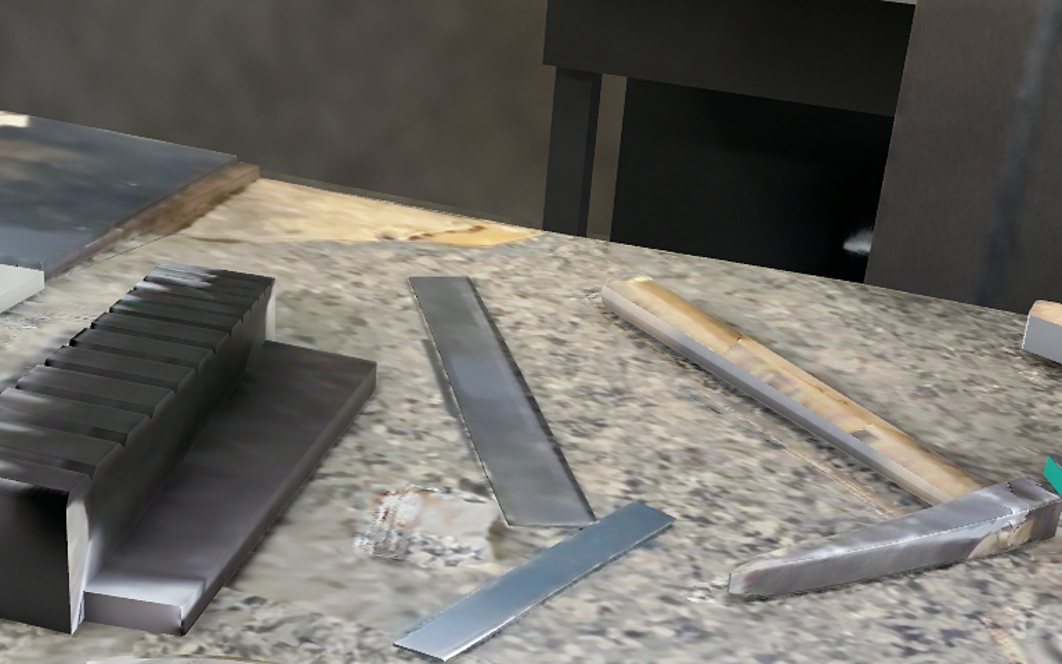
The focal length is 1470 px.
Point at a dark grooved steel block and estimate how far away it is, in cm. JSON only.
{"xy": [89, 516], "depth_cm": 51.0}
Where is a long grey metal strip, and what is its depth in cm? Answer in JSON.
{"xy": [472, 347], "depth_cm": 74.7}
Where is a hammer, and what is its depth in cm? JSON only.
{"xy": [794, 393], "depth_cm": 69.2}
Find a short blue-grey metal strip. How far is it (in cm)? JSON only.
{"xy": [545, 566], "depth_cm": 56.9}
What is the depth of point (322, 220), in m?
0.898
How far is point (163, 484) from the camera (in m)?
0.581
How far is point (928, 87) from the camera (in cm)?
115.0
